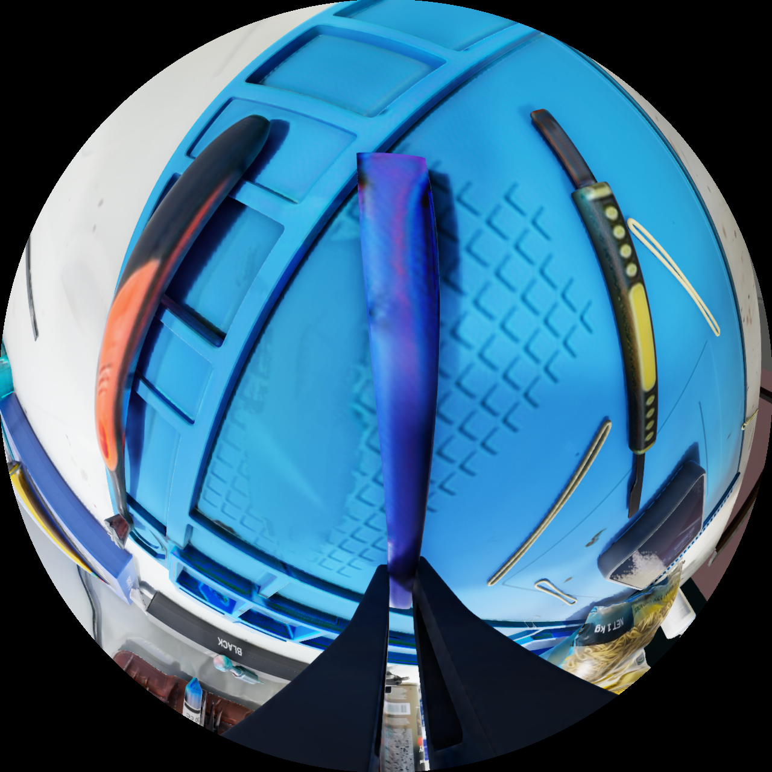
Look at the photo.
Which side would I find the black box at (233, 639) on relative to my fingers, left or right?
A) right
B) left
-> B) left
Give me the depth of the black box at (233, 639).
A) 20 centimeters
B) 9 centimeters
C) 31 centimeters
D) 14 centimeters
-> D) 14 centimeters
